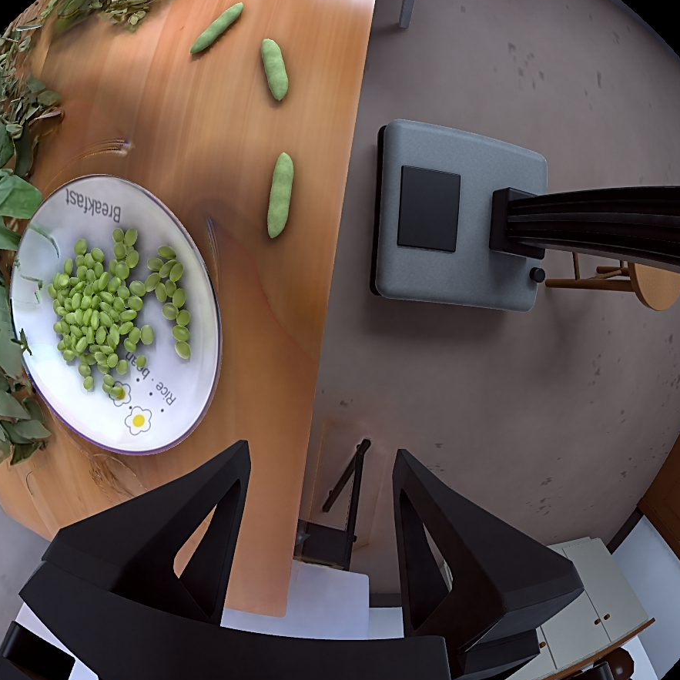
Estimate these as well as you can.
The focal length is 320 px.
How much distance separates the camera from the green edamame pod at [276, 223] in inches? Return JSON.
Answer: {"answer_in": 7.2}
Now find how far the green edamame pod at [276, 223] is from the spot at pixel [38, 219]. Use inches. Return JSON.
Answer: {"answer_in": 7.2}
Give me the depth of the spot at pixel [471, 107]. Use inches. Return JSON.
Answer: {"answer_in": 30.3}
